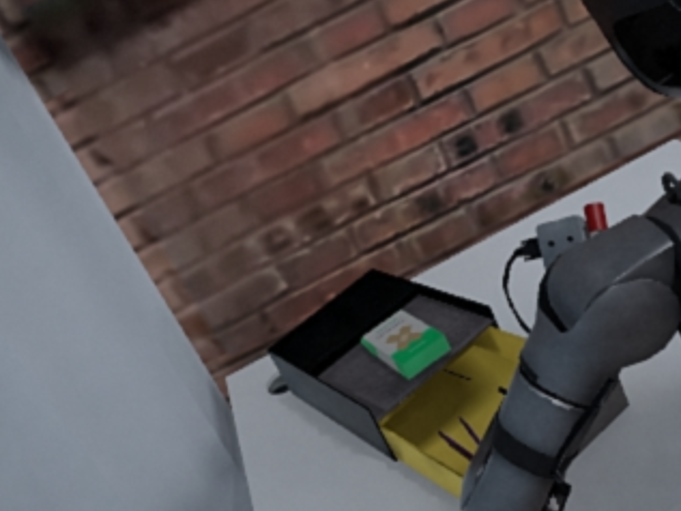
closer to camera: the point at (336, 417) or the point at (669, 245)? the point at (669, 245)
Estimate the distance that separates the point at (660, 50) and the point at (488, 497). 13.9 inches
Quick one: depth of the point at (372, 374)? 40.2 inches
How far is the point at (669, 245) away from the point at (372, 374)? 20.7 inches
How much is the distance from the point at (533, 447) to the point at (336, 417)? 19.0 inches
